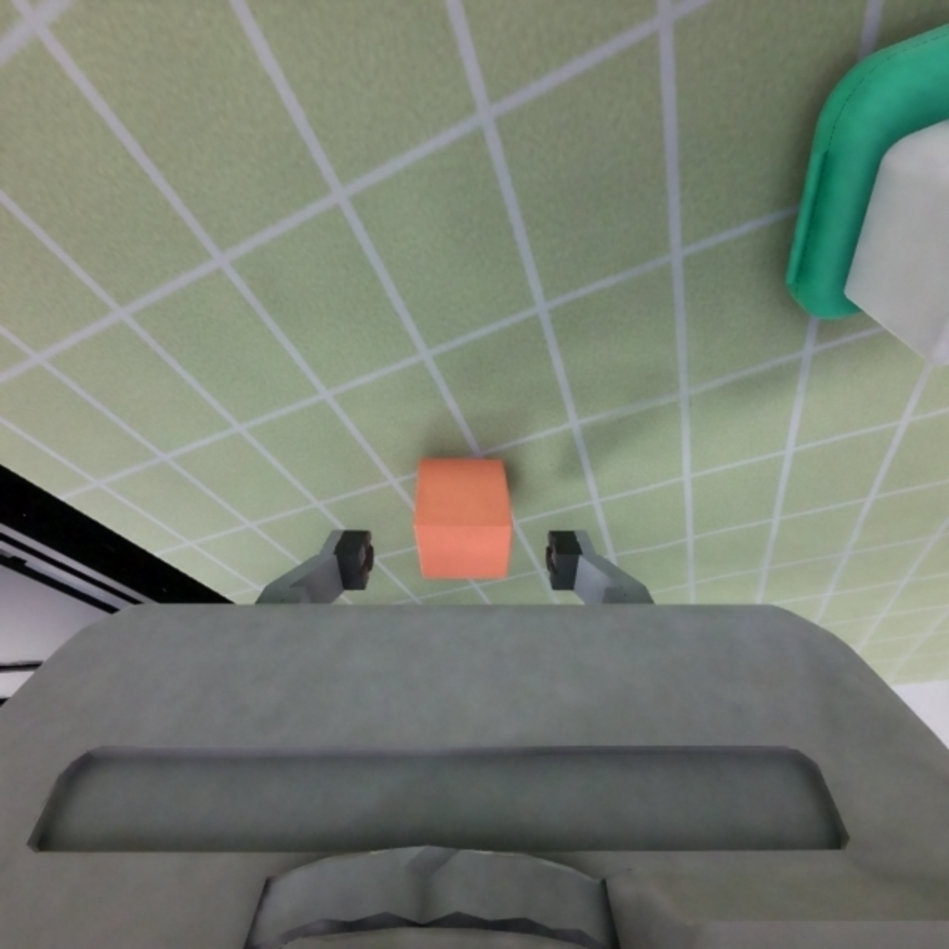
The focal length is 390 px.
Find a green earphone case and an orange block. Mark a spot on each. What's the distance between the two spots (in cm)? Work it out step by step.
Green earphone case: at (881, 94), depth ≈ 7.5 cm
Orange block: at (464, 503), depth ≈ 14.4 cm
Difference in the image plane ≈ 11.6 cm
Depth difference = 14.4 - 7.5 = 6.9 cm
Straight-line distance = sqrt(difference in the image plane^2 + depth difference^2) = sqrt(11.6^2 + 6.9^2) = 13.5 cm
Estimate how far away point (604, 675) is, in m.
0.091
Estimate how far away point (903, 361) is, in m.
0.133
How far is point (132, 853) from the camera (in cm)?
6.4
